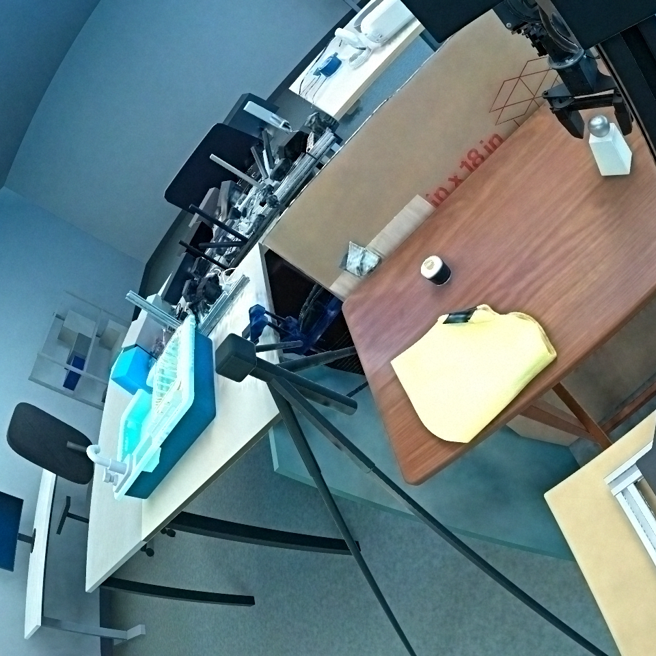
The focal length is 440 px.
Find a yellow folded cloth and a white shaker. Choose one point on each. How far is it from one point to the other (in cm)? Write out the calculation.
Yellow folded cloth: pixel (488, 370), depth: about 43.2 cm
White shaker: pixel (617, 153), depth: about 39.3 cm
Gap across the image: about 27.6 cm
Depth gap = 43.2 - 39.3 = 3.9 cm
Total distance = sqrt(gap across the image^2 + depth gap^2) = sqrt(27.6^2 + 3.9^2) = 27.9 cm
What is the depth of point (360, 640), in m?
1.135
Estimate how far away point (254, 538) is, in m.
1.055
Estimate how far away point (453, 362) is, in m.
0.475
